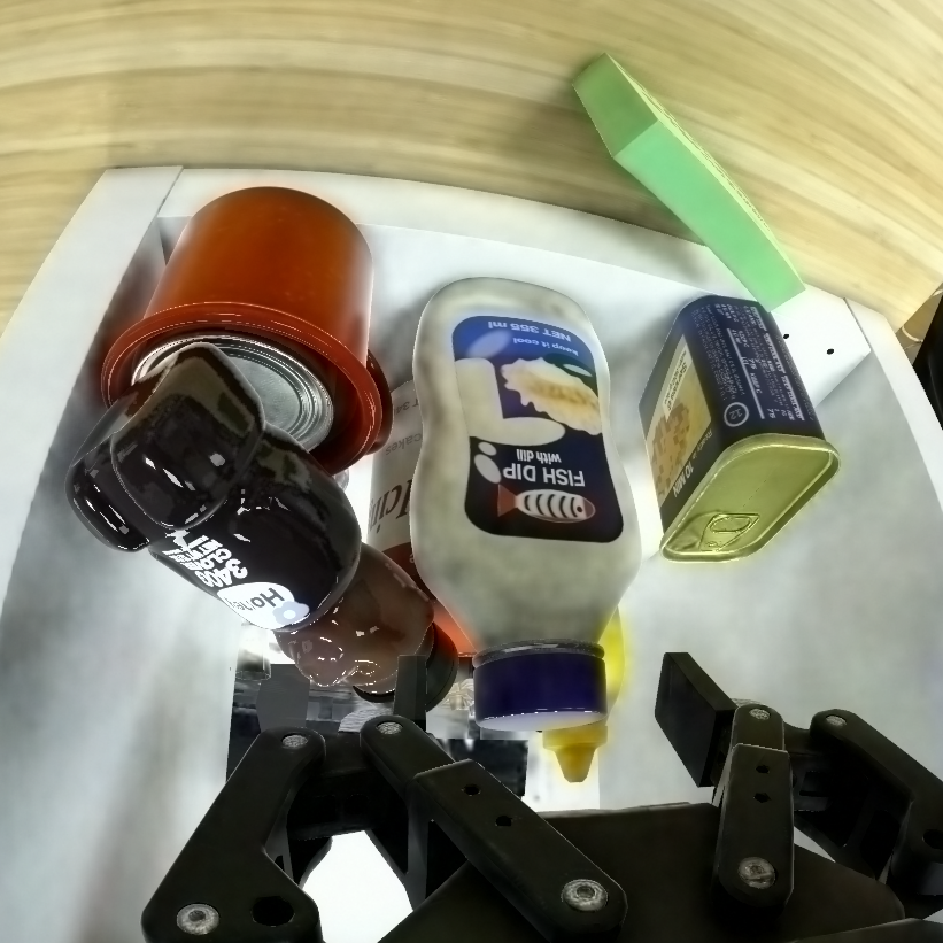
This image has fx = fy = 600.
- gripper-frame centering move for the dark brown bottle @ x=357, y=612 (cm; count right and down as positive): [-5.5, -1.3]
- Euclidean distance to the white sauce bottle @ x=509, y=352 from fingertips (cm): 11.5
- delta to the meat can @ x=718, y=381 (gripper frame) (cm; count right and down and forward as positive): [+7.8, -8.9, +6.0]
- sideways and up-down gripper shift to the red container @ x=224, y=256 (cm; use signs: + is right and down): [-9.5, -12.3]
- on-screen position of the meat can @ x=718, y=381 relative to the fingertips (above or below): above
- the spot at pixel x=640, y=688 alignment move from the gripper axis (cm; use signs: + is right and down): [+14.4, +14.4]
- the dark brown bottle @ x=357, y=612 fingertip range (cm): 5.9
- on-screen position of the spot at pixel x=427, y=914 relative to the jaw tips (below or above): below
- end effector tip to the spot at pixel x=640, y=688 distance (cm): 33.8
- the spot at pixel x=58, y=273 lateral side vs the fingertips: left
